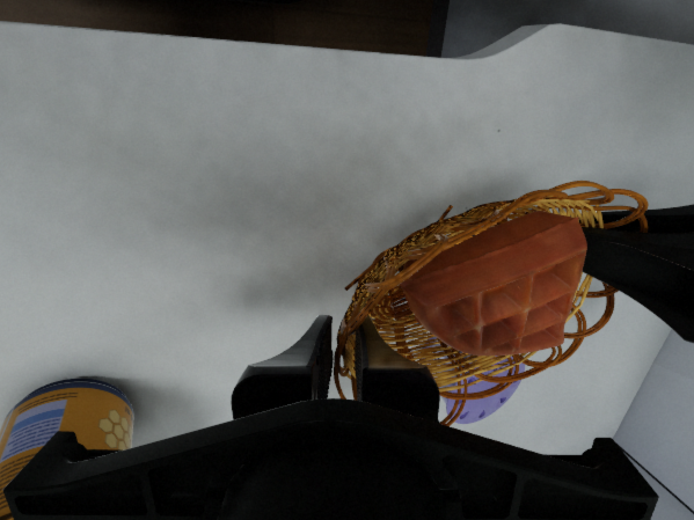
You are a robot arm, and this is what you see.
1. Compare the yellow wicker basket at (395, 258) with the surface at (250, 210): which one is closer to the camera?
the yellow wicker basket at (395, 258)
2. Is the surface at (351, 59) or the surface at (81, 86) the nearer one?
the surface at (81, 86)
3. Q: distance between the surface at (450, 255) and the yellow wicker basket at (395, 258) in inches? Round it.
1 in
